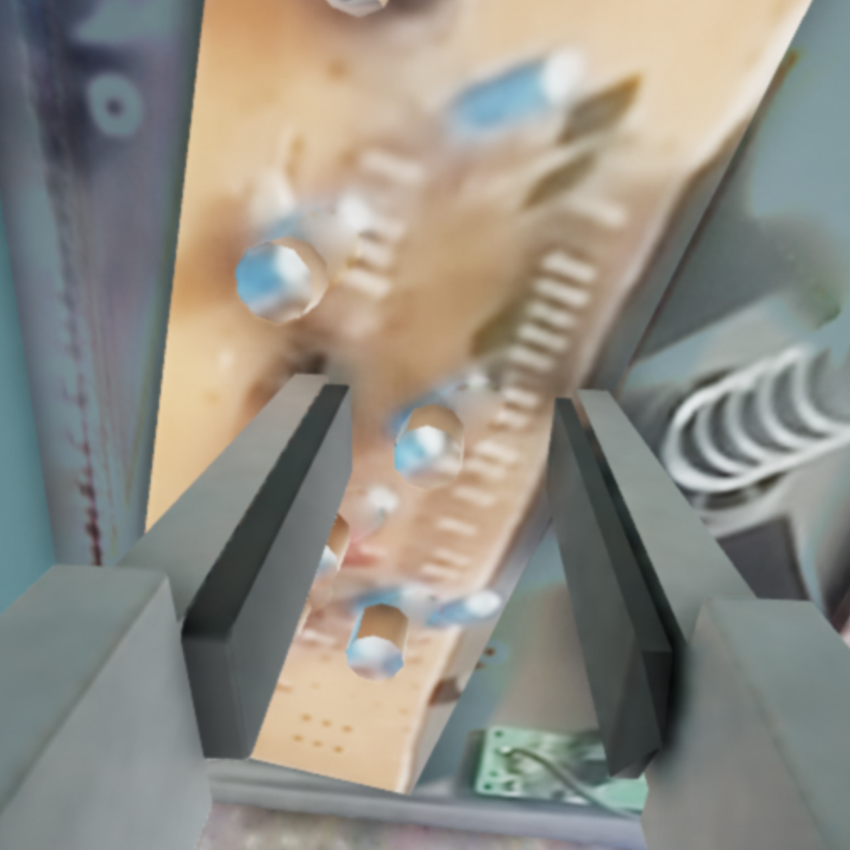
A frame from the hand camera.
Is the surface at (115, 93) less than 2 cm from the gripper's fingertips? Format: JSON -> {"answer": false}
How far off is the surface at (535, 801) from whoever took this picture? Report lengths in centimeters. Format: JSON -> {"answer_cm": 13.0}
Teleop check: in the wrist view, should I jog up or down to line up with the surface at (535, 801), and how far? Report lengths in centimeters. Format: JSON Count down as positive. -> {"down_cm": 8.7}
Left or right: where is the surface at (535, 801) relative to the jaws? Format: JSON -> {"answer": "right"}
